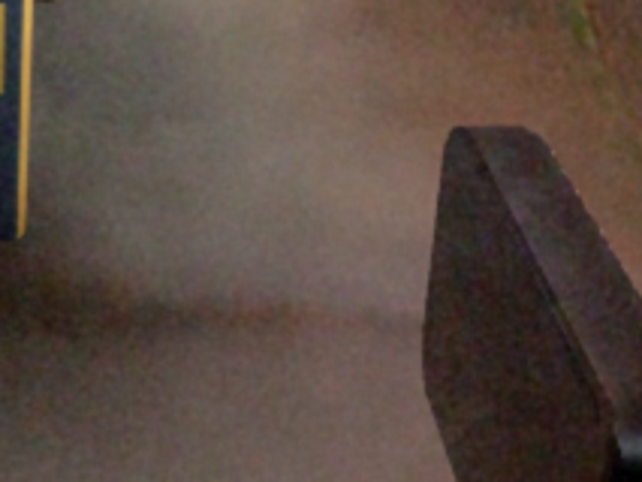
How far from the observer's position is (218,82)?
238 millimetres

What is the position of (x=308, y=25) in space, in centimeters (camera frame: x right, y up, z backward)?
(-0.2, 3.4, -25.0)

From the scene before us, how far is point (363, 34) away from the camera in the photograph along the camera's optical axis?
0.822ft

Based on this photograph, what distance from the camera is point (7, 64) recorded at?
0.605 feet

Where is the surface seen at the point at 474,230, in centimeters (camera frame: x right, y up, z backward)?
(1.0, 0.1, -10.4)

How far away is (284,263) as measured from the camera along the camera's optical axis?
21.6 cm

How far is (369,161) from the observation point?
23.2cm

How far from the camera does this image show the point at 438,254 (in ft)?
0.374

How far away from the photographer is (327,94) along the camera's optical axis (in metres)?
0.240

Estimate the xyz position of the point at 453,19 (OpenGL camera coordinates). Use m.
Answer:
(0.021, 0.036, -0.256)

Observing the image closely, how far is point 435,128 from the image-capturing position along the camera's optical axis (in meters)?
0.239

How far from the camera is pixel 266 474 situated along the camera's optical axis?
0.192m

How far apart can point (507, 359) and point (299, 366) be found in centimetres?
10.9
